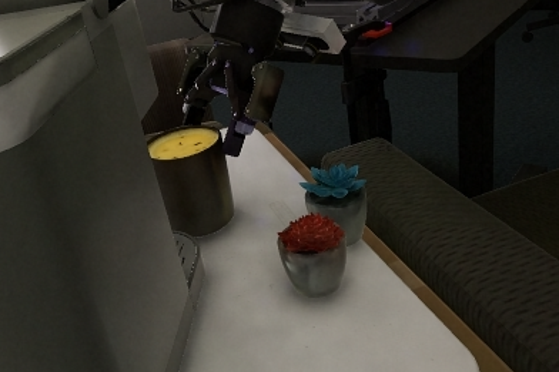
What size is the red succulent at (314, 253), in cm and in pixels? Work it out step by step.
Physical size ≈ 7.6 cm
Edge pixels: (305, 215), (325, 296)
Apparent size = √((325 - 305)² + (296 - 215)²) = 83 px
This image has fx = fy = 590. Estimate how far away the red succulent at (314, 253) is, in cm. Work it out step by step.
Distance from the camera = focal length · physical size / apparent size = 590 · 7.6 / 83 = 54.0 cm
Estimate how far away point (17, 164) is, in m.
0.292
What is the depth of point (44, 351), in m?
0.340
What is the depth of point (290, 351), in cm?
48.6
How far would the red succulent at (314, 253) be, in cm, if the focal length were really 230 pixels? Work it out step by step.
Distance from the camera = focal length · physical size / apparent size = 230 · 7.6 / 83 = 21.1 cm
